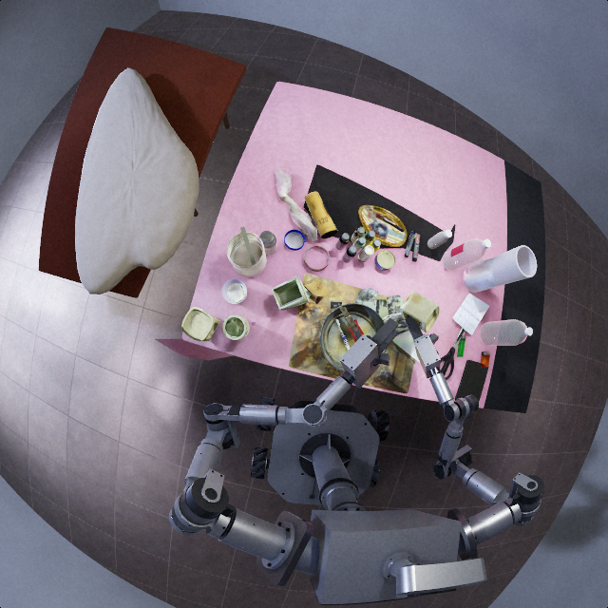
The straight-line distance between pixel (287, 411) and the gold rimmed tray seen at (386, 232) is 0.676 metres.
As far as I can tell, the gold rimmed tray seen at (386, 232) is 0.988 metres from the camera.
Comparing pixel (436, 555) and the white hollow cylinder seen at (519, 260), the smaller distance from the camera belongs to pixel (436, 555).
Pixel (300, 562) is at a depth of 0.435 metres.
From where the picture was taken, the creased white paper seen at (475, 314) is about 0.969 metres away.
Comparing how far the white plastic bag seen at (282, 186) and the pale square block seen at (427, 310) are from the camera, the nearer is the pale square block.
Along the camera's viewing axis, pixel (435, 383) is 0.726 metres out.
